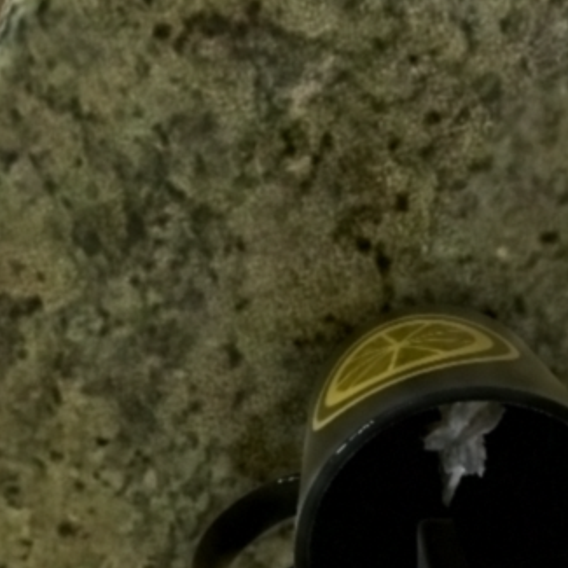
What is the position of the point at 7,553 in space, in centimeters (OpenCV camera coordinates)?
(-9.9, 9.7, 29.6)

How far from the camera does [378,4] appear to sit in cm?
25.8

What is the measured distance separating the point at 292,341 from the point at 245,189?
52mm

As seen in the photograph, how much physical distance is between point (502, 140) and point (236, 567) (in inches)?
6.82

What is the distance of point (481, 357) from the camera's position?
200 mm

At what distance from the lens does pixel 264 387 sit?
28.0 centimetres

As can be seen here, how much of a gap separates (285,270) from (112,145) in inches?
2.61

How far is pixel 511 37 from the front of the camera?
257 mm

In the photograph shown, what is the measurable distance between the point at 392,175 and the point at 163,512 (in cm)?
14.1

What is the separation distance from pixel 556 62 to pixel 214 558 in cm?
18.3

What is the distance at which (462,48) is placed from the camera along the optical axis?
0.258 m

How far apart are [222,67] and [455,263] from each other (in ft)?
0.312

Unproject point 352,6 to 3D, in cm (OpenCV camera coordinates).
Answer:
(2.1, -8.3, 25.9)

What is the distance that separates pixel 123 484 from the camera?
0.289 metres

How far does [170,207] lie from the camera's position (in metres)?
0.272

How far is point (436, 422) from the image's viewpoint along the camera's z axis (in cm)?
26.3

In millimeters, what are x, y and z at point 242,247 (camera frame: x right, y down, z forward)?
(-13, -11, 273)

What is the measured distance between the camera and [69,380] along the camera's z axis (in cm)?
28.4
